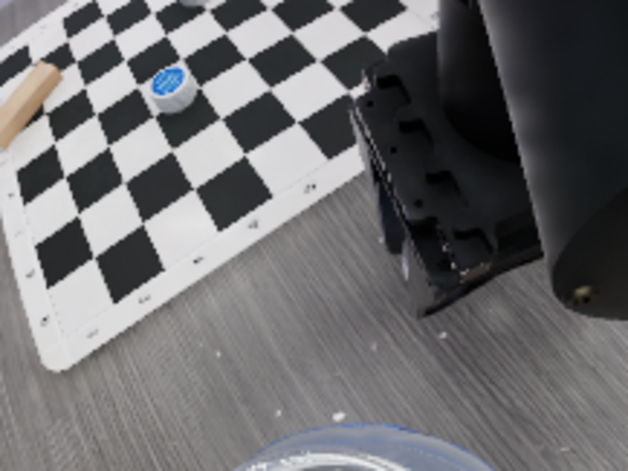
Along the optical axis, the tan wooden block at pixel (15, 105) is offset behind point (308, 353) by 13 cm.
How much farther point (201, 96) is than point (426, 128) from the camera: 22 cm.
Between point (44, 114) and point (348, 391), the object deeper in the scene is point (44, 114).
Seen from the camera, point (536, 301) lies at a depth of 27 cm.
